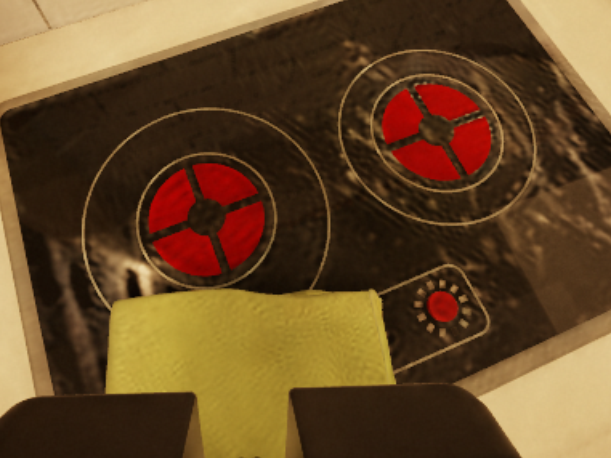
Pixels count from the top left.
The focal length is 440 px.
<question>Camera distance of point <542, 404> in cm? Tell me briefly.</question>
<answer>That's 19 cm.</answer>
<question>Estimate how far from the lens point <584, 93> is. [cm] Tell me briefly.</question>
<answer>Depth: 22 cm.</answer>
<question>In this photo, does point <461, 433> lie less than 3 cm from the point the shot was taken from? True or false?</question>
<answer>False</answer>
